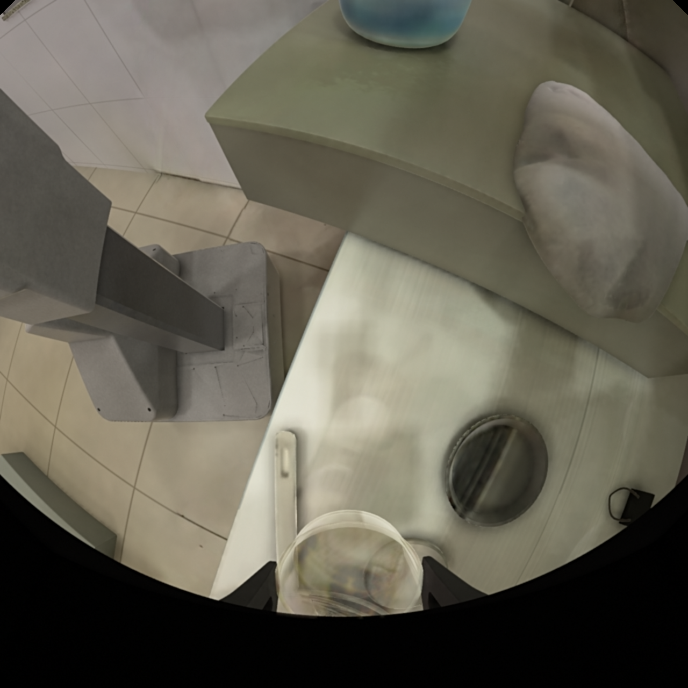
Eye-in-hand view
Please determine how far apart point column 428, row 102 and point column 259, row 274 are. Answer in inches. Return JSON.
=> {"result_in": 30.5}
Estimate the distance from the camera to the small black block at column 642, row 501. Answer in inches. Return JSON.
=> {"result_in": 7.9}
Are the camera and point column 428, row 102 less than 10 in apart? Return JSON.
=> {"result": true}
